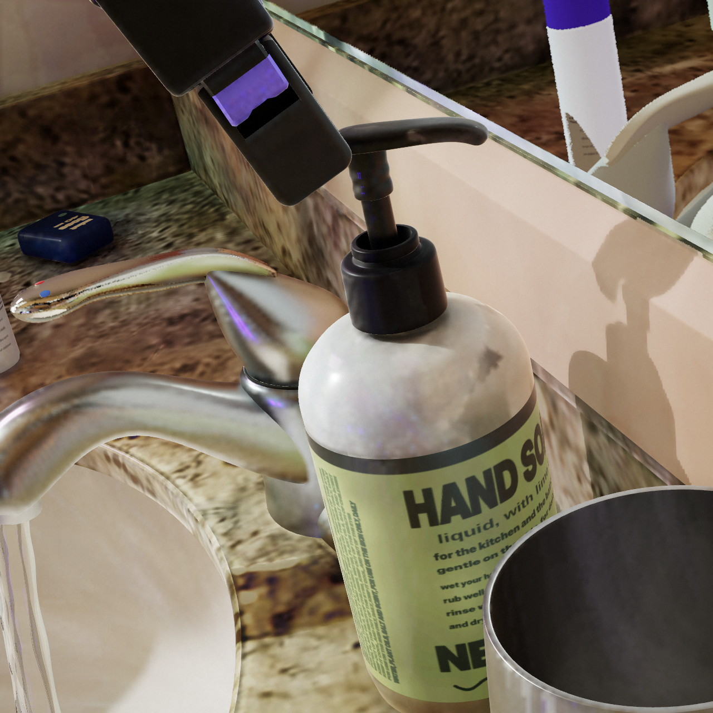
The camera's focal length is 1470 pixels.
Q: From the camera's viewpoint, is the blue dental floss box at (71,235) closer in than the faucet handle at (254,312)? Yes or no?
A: no
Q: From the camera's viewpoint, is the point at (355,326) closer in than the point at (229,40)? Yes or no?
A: no
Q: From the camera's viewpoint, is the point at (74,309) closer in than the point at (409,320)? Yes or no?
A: no
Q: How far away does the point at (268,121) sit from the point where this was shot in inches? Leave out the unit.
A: 13.9
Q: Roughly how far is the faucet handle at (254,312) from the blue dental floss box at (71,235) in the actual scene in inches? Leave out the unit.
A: 14.3
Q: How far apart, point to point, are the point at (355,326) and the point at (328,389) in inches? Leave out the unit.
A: 0.8
